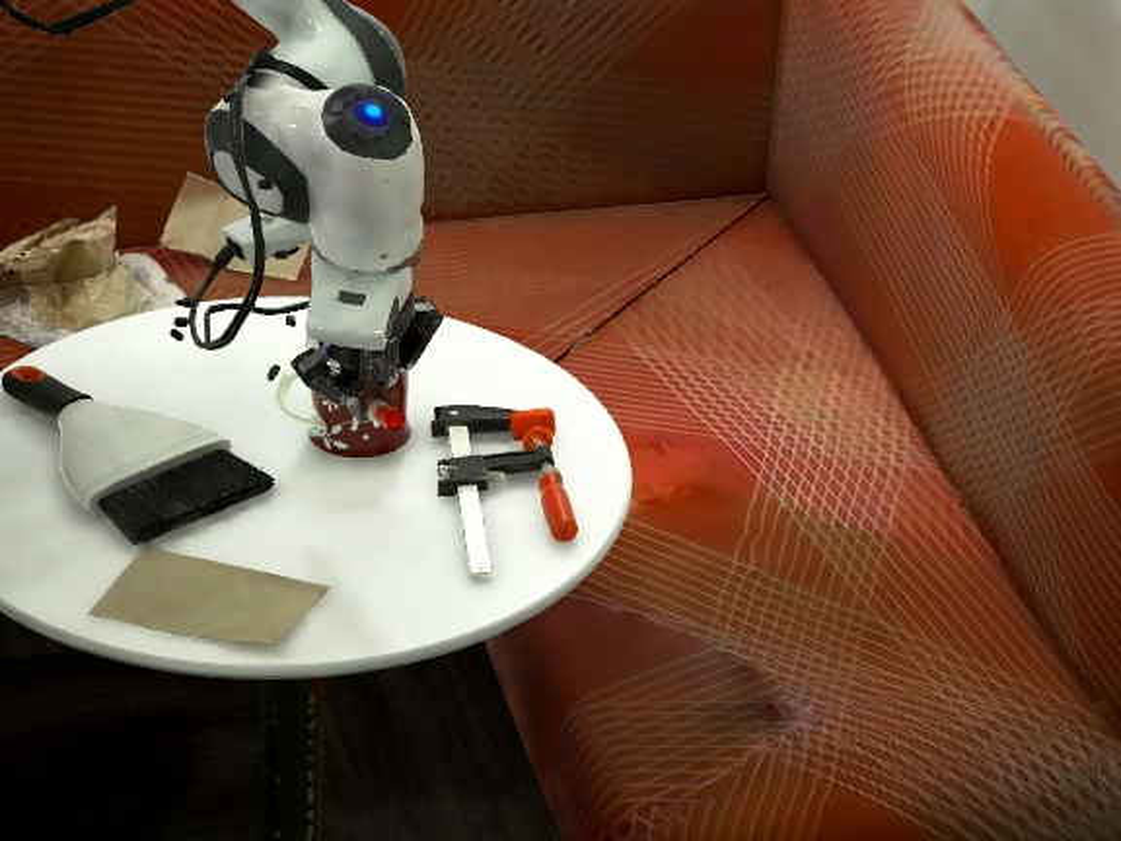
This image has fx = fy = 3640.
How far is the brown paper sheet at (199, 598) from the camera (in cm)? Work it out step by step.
Physical span ≈ 16.2 cm
Edge pixels: (114, 581), (298, 618)
Span in the image = √((298 − 114)² + (618 − 581)²) = 188 px
Distance from the camera = focal length × physical span / span in the image = 3640 × 16.2 / 188 = 313.7 cm
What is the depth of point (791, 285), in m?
4.078
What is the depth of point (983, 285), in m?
3.617
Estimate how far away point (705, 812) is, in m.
3.231
